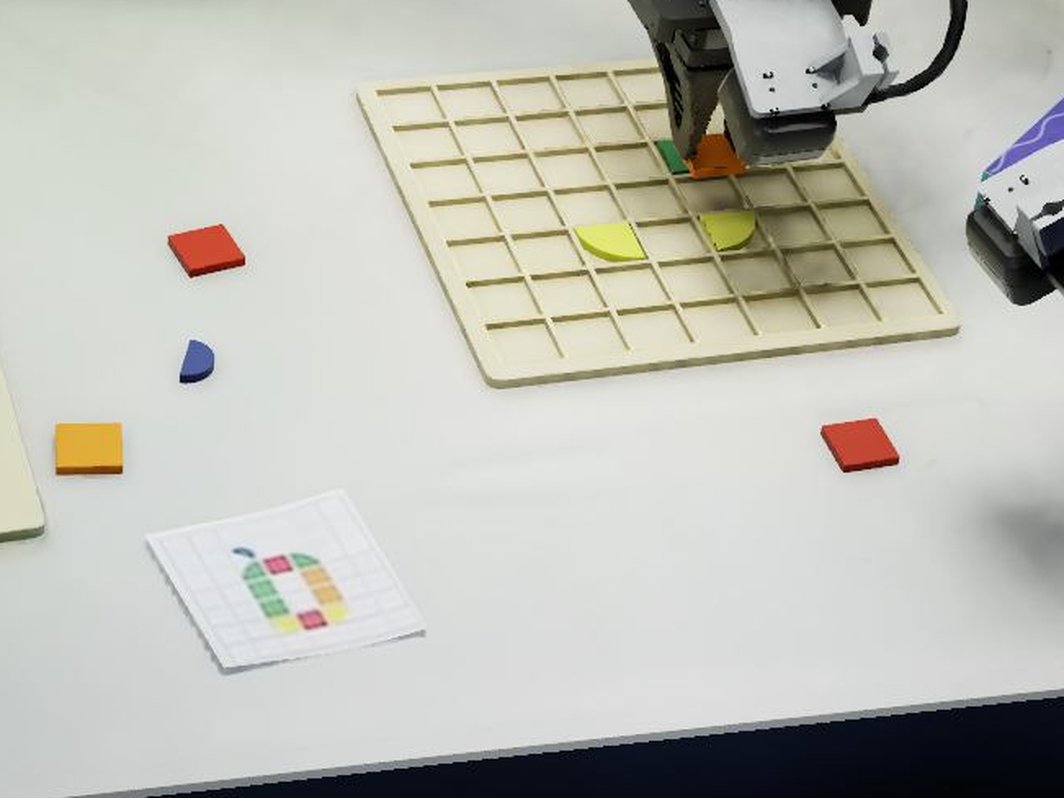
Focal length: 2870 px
1. Confirm or deny: the white pattern card is wider than 0.1 metres. Return a boolean.
False
2. From where this photo was taken, how far away is the red square tile at column 849, row 453?
About 1.200 metres
